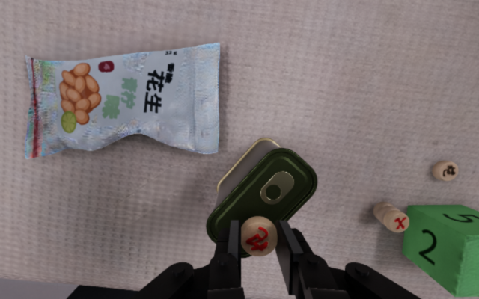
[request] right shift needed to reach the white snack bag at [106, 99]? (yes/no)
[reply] no
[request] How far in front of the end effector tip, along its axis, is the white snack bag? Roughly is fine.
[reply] Around 3 inches to go.
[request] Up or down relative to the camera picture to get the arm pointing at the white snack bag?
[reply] In the picture, up.
